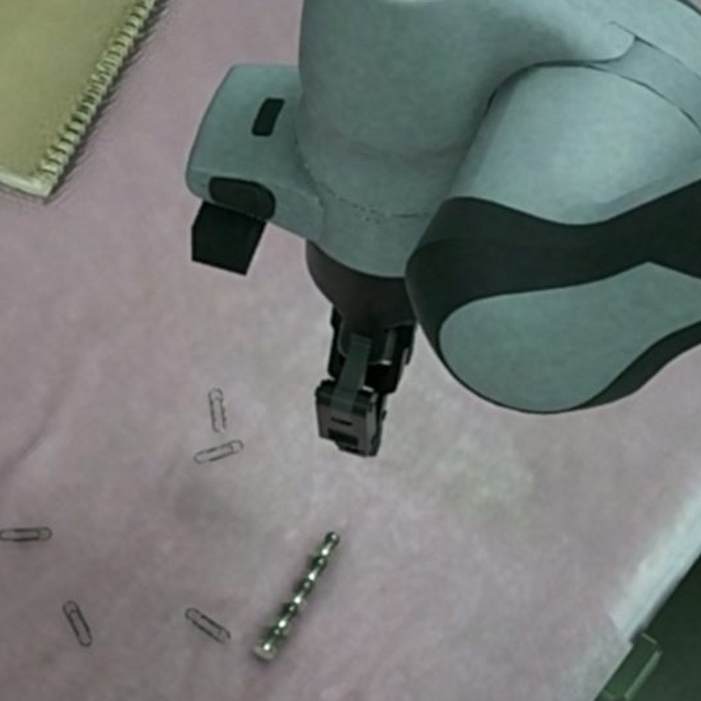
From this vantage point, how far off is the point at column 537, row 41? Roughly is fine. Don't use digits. ninety-eight centimetres
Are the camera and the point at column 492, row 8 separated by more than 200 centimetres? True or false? false
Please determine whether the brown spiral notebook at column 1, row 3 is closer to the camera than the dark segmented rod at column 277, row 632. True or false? false
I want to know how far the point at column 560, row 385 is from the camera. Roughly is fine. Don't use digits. ninety-six centimetres
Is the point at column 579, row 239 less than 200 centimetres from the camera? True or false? true
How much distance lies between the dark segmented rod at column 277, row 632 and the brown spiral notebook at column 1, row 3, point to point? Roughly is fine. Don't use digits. forty-six centimetres
